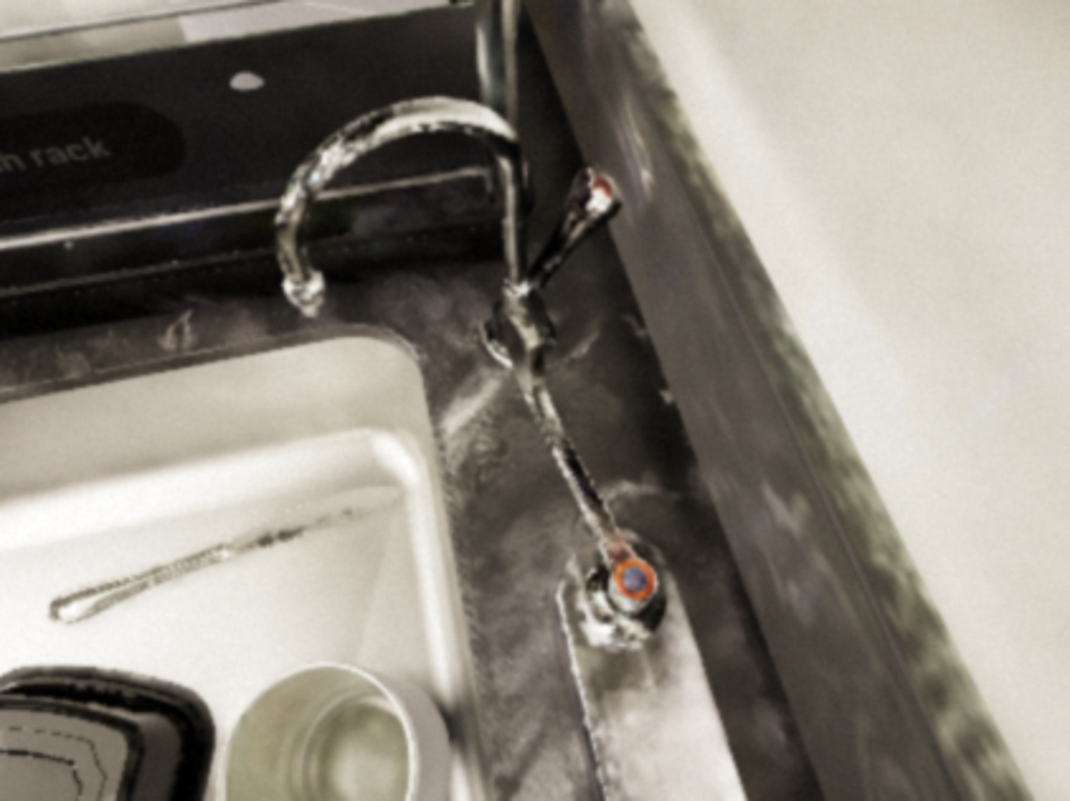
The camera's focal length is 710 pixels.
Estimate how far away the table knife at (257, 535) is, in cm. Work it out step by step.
Actual span ≈ 22.1 cm
Opposite edges: (48, 615), (390, 486)
Apparent span = sqrt((390 - 48)^2 + (615 - 486)^2) = 366 px
Depth = focal length * actual span / apparent span = 710 * 22.1 / 366 = 42.9 cm
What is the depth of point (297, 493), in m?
0.482
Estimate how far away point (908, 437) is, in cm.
19.7
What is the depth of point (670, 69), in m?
0.312
